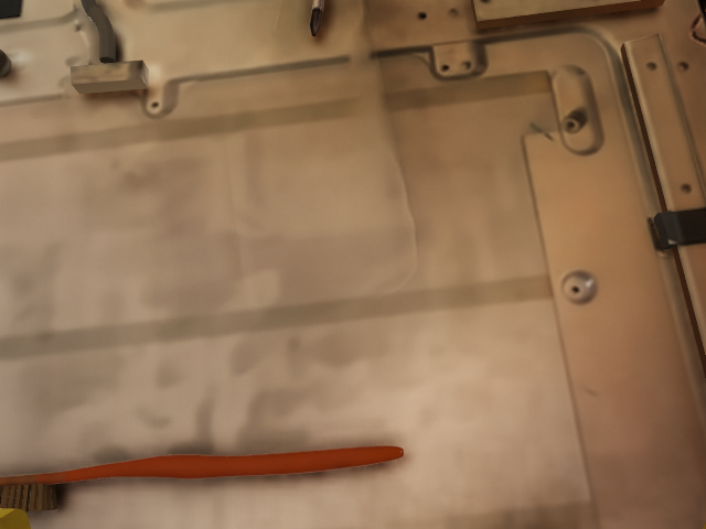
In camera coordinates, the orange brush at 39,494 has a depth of 0.268 m.
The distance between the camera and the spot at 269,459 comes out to 0.265 m.
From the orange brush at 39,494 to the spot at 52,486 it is 0.010 m.
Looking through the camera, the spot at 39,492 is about 0.268 m away.
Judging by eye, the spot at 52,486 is 0.277 m from the camera.
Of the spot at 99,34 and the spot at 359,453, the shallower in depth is the spot at 359,453.
